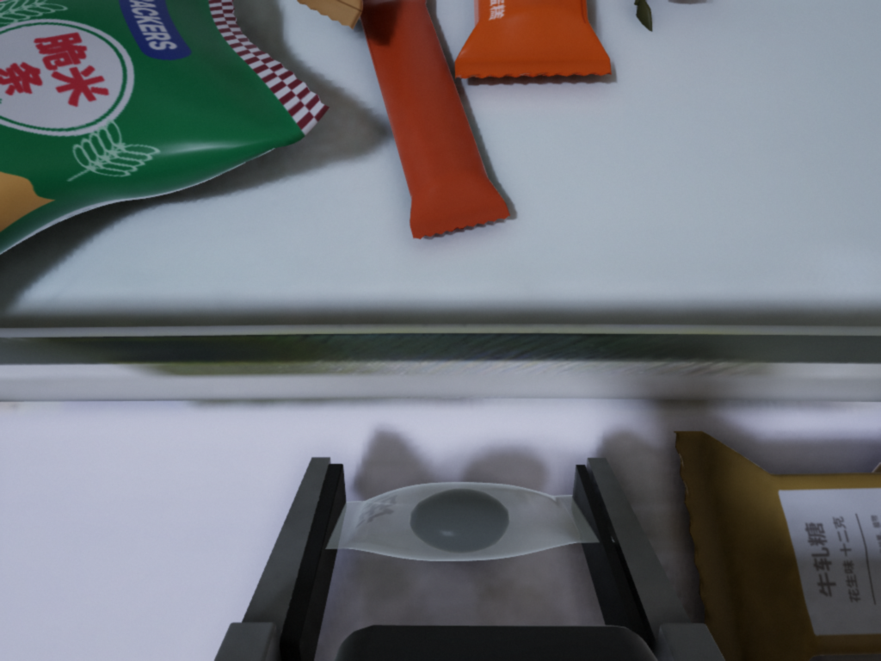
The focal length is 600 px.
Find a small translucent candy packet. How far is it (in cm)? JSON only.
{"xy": [394, 521], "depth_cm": 11.4}
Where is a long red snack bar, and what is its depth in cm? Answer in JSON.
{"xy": [415, 57], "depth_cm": 20.0}
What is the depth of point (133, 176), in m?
0.16
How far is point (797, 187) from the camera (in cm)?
19.1
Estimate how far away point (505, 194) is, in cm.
19.0
